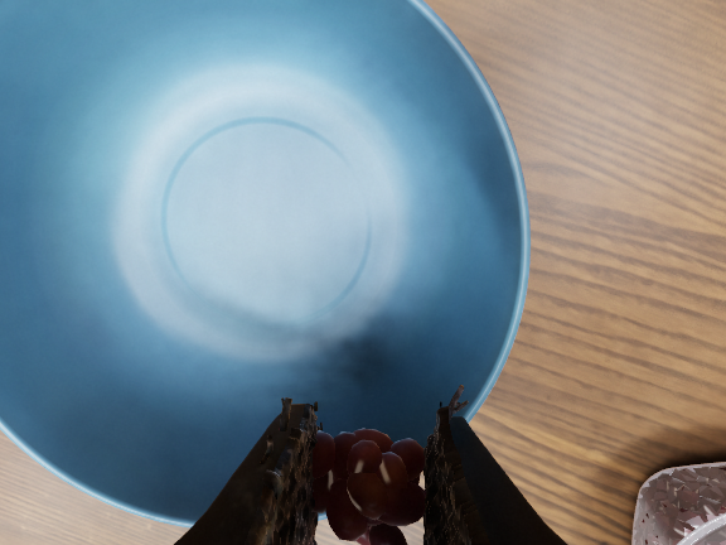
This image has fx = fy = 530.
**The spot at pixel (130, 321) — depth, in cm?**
About 20.8 cm

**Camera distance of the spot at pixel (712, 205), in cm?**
About 23.6 cm

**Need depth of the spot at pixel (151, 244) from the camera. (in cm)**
About 20.9 cm

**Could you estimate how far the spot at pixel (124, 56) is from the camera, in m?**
About 0.175 m

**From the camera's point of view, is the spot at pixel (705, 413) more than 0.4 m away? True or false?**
False

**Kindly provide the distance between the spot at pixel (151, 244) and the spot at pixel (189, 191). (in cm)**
About 2.6 cm

